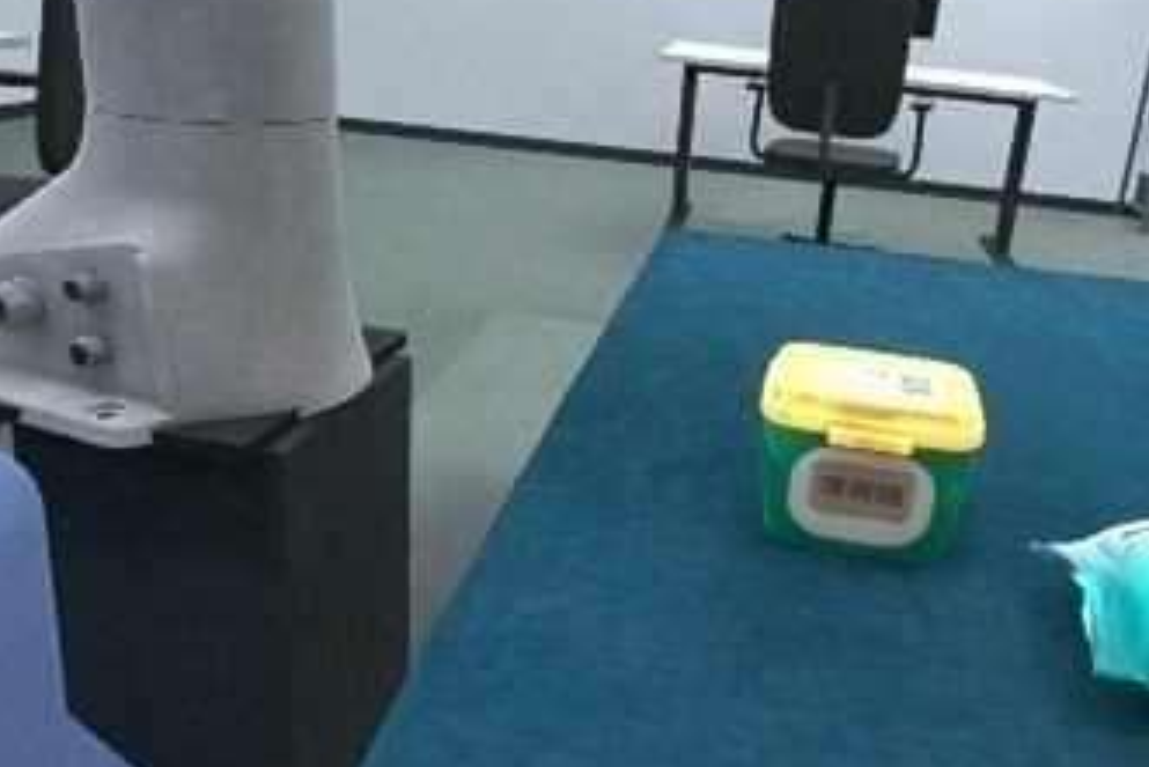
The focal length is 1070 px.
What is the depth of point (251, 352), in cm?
50.3
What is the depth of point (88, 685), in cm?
55.3
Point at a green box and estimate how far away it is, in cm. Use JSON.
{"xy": [855, 449], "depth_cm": 42.5}
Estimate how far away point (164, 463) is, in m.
0.50
